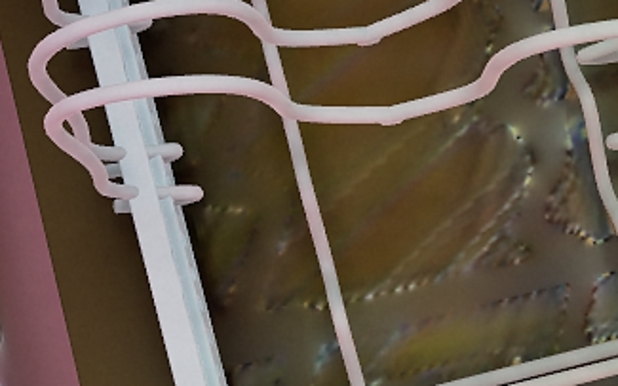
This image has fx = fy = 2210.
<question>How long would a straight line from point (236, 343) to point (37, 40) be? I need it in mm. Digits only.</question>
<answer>116</answer>
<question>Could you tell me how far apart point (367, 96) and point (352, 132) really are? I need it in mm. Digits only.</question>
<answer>12</answer>
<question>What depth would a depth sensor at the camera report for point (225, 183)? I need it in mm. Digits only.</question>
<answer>687</answer>
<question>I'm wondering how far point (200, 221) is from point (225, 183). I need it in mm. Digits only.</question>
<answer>14</answer>
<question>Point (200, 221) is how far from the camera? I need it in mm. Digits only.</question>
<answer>685</answer>
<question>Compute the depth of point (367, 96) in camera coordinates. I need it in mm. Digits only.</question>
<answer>689</answer>
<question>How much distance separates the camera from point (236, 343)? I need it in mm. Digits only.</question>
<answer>678</answer>
